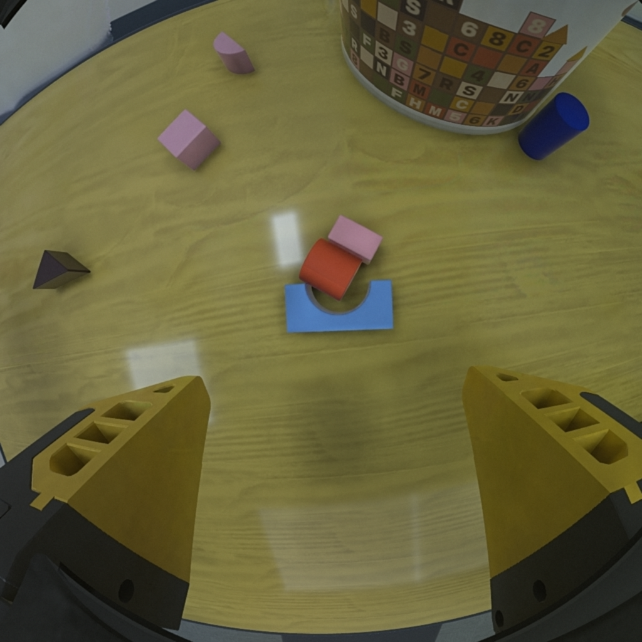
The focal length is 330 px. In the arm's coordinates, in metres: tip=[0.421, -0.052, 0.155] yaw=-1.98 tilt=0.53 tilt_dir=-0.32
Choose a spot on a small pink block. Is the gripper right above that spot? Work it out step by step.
Small pink block: pixel (366, 248)
Spot straight below the gripper: (343, 336)
Gap right in the picture ≈ 0.016 m
Gap up in the picture ≈ 0.053 m
Picture right, in the arm's axes = (cos(yaw), sin(yaw)) = (cos(-1.98), sin(-1.98)) = (-0.398, -0.917)
Picture up, in the arm's axes = (-sin(yaw), cos(yaw)) = (0.917, -0.398)
Move = gap right × picture right + gap up × picture up = 0.016 × (-0.398, -0.917) + 0.053 × (0.917, -0.398) = (0.042, -0.036) m
Goal = tip + move = (0.421, -0.052) + (0.042, -0.036) = (0.463, -0.088) m
Length of the move = √(0.042² + (-0.036)²) = 0.055 m
Lined up (within 0.02 m)? 0.055 ≥ 0.02, so no
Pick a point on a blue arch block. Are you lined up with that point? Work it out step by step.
Blue arch block: pixel (305, 308)
Spot straight below the gripper: (343, 336)
Gap right in the picture ≈ -0.020 m
Gap up in the picture ≈ 0.021 m
Picture right, in the arm's axes = (cos(yaw), sin(yaw)) = (cos(-1.98), sin(-1.98)) = (-0.398, -0.917)
Picture up, in the arm's axes = (-sin(yaw), cos(yaw)) = (0.917, -0.398)
Move = gap right × picture right + gap up × picture up = -0.020 × (-0.398, -0.917) + 0.021 × (0.917, -0.398) = (0.027, 0.010) m
Goal = tip + move = (0.421, -0.052) + (0.027, 0.010) = (0.448, -0.042) m
Length of the move = √(0.027² + 0.010²) = 0.029 m
Lined up (within 0.02 m)? 0.029 ≥ 0.02, so no
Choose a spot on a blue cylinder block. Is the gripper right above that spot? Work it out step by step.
Blue cylinder block: pixel (572, 118)
Spot straight below the gripper: (343, 336)
Gap right in the picture ≈ 0.151 m
Gap up in the picture ≈ 0.132 m
Picture right, in the arm's axes = (cos(yaw), sin(yaw)) = (cos(-1.98), sin(-1.98)) = (-0.398, -0.917)
Picture up, in the arm's axes = (-sin(yaw), cos(yaw)) = (0.917, -0.398)
Move = gap right × picture right + gap up × picture up = 0.151 × (-0.398, -0.917) + 0.132 × (0.917, -0.398) = (0.061, -0.191) m
Goal = tip + move = (0.421, -0.052) + (0.061, -0.191) = (0.482, -0.243) m
Length of the move = √(0.061² + (-0.191)²) = 0.201 m
Lined up (within 0.02 m)? 0.201 ≥ 0.02, so no
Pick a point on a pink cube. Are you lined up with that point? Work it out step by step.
Pink cube: pixel (189, 141)
Spot straight below the gripper: (343, 336)
Gap right in the picture ≈ -0.093 m
Gap up in the picture ≈ 0.136 m
Picture right, in the arm's axes = (cos(yaw), sin(yaw)) = (cos(-1.98), sin(-1.98)) = (-0.398, -0.917)
Picture up, in the arm's axes = (-sin(yaw), cos(yaw)) = (0.917, -0.398)
Move = gap right × picture right + gap up × picture up = -0.093 × (-0.398, -0.917) + 0.136 × (0.917, -0.398) = (0.162, 0.031) m
Goal = tip + move = (0.421, -0.052) + (0.162, 0.031) = (0.583, -0.021) m
Length of the move = √(0.162² + 0.031²) = 0.165 m
Lined up (within 0.02 m)? 0.165 ≥ 0.02, so no
